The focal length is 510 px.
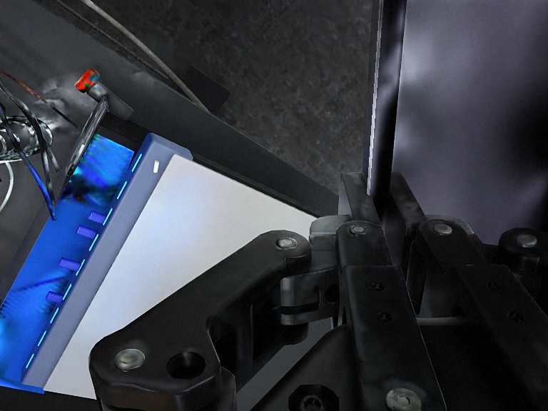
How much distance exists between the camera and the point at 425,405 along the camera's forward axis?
7.4 cm

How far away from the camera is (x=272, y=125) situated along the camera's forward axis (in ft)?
5.222

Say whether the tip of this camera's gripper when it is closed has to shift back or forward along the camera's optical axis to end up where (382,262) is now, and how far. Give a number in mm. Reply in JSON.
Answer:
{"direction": "back", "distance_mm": 57}

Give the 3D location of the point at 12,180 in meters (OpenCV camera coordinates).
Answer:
(-0.338, -0.033, 0.660)

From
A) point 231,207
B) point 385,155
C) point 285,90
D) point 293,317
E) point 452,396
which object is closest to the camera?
point 452,396

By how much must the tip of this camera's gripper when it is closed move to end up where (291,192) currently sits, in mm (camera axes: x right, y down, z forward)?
(-3, -20, 662)

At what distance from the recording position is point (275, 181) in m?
0.816

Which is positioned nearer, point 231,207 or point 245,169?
point 231,207

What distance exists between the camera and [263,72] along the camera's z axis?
1506mm

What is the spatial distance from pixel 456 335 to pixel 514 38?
0.122 meters

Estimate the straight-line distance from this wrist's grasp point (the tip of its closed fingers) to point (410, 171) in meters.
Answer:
0.024

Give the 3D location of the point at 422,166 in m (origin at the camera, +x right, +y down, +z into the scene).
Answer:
(0.054, -0.014, 0.185)

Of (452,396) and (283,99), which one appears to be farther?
(283,99)

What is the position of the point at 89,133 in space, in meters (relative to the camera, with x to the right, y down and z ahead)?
(-0.226, -0.089, 0.626)

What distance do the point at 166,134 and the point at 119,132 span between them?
0.374ft

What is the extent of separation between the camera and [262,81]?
59.73 inches

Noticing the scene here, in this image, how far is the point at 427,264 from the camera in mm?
121

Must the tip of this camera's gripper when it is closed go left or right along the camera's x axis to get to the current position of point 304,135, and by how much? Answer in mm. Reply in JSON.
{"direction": "right", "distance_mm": 66}

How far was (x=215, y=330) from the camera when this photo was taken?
101 mm

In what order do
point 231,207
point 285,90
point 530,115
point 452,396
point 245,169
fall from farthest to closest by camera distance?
point 285,90 > point 245,169 > point 231,207 > point 530,115 > point 452,396

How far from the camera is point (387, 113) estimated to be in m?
0.141

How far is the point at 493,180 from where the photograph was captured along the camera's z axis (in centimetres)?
19.9

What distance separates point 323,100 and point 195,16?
1.556 ft

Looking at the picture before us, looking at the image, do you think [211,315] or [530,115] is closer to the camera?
[211,315]

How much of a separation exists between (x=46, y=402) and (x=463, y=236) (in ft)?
2.570

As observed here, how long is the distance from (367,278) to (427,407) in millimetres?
32
